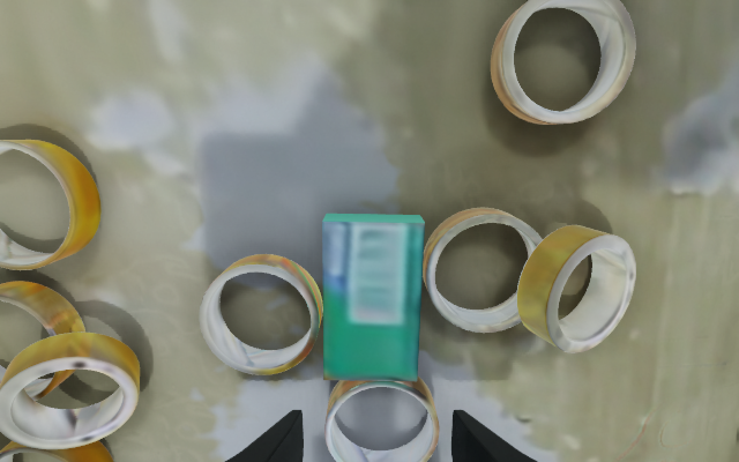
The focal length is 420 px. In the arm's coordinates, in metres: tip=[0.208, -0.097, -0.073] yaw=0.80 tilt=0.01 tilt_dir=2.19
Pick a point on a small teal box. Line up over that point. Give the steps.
Small teal box: pixel (394, 258)
Spot straight below the gripper: (376, 380)
Gap right in the picture ≈ 0.005 m
Gap up in the picture ≈ 0.048 m
Picture right, in the arm's axes = (cos(yaw), sin(yaw)) = (cos(0.80), sin(0.80)) = (0.697, 0.717)
Picture up, in the arm's axes = (-sin(yaw), cos(yaw)) = (-0.717, 0.697)
Move = gap right × picture right + gap up × picture up = 0.005 × (0.697, 0.717) + 0.048 × (-0.717, 0.697) = (-0.031, 0.037) m
New position = tip + move = (0.208, -0.097) + (-0.031, 0.037) = (0.177, -0.060) m
Distance to move = √((-0.031)² + 0.037²) = 0.048 m
Lined up already (within 0.02 m)? 0.048 ≥ 0.02, so no
